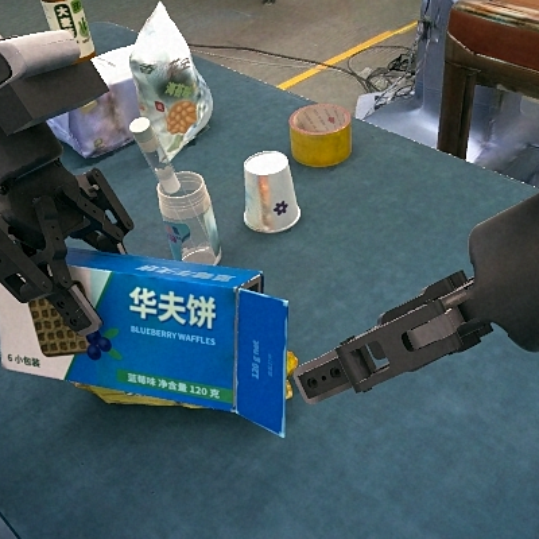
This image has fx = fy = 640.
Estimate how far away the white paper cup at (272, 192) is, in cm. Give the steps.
Real size ≈ 10.4 cm
Opposite edges: (272, 151), (272, 233)
Size in pixels = 233 − 151 = 82 px
Depth = focal length × real size / size in pixels = 640 × 10.4 / 82 = 81.2 cm
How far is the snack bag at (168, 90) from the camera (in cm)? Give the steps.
Real size ≈ 17.9 cm
Opposite edges: (140, 33), (192, 138)
Size in pixels = √((192 − 140)² + (138 − 33)²) = 117 px
Depth = focal length × real size / size in pixels = 640 × 17.9 / 117 = 97.9 cm
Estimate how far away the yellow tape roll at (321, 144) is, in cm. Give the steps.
Real size ≈ 8.9 cm
Opposite edges: (289, 135), (351, 135)
Size in pixels = 351 − 289 = 62 px
Depth = focal length × real size / size in pixels = 640 × 8.9 / 62 = 91.9 cm
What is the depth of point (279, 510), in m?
0.55
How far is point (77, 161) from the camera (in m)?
0.98
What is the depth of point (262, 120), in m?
1.05
